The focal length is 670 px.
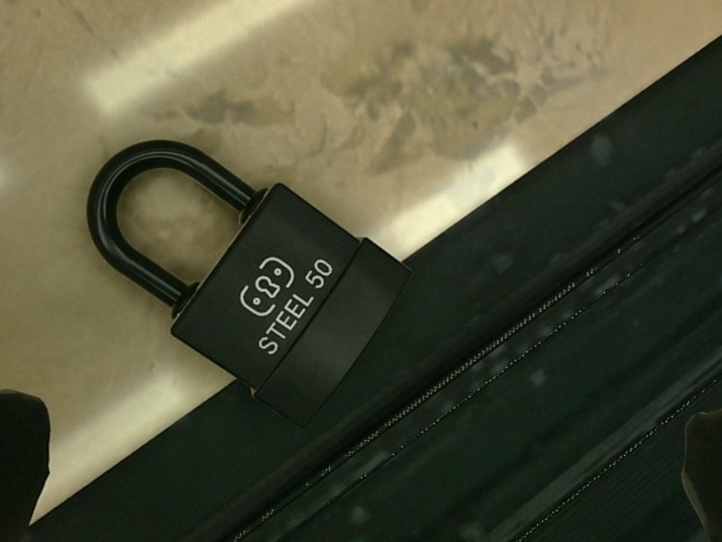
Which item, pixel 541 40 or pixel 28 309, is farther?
pixel 541 40

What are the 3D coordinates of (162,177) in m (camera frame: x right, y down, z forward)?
(-0.060, -0.028, 0.201)

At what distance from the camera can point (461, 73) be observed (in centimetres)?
22.1

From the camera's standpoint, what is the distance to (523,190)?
24.4 centimetres

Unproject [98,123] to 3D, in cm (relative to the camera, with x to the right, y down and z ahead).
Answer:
(-7.7, -4.3, 19.6)

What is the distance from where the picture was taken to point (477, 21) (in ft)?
0.72

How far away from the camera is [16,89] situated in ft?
0.62

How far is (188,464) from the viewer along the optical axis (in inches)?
8.80

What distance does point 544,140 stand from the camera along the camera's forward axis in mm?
231

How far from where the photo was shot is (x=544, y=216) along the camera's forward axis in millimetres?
247

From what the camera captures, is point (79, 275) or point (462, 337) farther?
point (462, 337)

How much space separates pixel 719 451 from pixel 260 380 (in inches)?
5.20

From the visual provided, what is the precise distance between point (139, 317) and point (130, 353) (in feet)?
0.04

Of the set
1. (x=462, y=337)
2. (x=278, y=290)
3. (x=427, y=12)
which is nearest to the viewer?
(x=278, y=290)

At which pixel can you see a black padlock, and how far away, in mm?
(274, 331), 186 mm

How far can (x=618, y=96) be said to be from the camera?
9.29 inches

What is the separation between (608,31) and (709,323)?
0.11 metres

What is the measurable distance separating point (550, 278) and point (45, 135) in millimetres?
174
